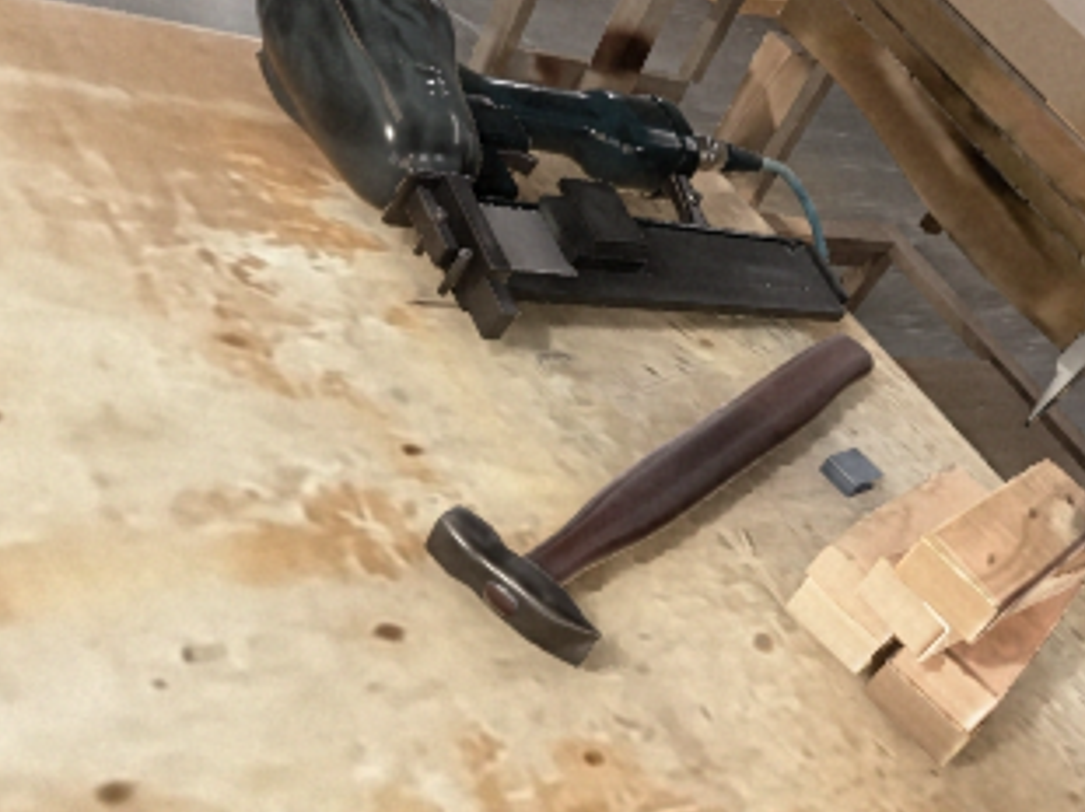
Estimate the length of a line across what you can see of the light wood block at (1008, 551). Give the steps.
True size ≈ 4.9 cm
Edge pixels: (969, 505), (1039, 586)
Size in pixels = √((1039 - 969)² + (586 - 505)²) = 107 px
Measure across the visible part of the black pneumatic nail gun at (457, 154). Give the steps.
True size ≈ 33.3 cm
Edge pixels: (262, 48), (756, 318)
Size in pixels = √((756 - 262)² + (318 - 48)²) = 563 px
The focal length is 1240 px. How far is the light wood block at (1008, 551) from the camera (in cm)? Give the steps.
Distance = focal length × true size / size in pixels = 1240 × 4.9 / 107 = 56.8 cm
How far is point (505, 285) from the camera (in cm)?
66.0
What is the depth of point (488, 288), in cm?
63.8
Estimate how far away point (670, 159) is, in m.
0.827
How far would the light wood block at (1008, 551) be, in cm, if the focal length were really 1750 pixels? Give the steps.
Distance = focal length × true size / size in pixels = 1750 × 4.9 / 107 = 80.1 cm
